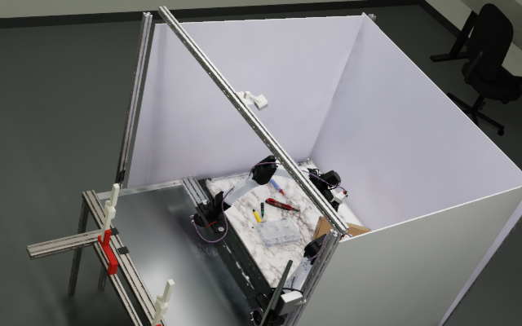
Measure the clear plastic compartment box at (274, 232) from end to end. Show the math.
Actual size: about 20.8 cm
Endpoints: (258, 235), (297, 229)
Size in the image = sqrt((297 - 258)^2 + (235 - 229)^2) = 39 px
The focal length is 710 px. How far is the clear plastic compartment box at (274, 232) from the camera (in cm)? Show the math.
Distance = focal length * actual size / size in the image = 710 * 20.8 / 39 = 378.7 cm
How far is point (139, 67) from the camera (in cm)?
308.0
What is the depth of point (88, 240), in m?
3.205
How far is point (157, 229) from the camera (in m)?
3.372
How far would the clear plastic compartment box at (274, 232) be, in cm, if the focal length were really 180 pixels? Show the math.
Distance = focal length * actual size / size in the image = 180 * 20.8 / 39 = 96.0 cm
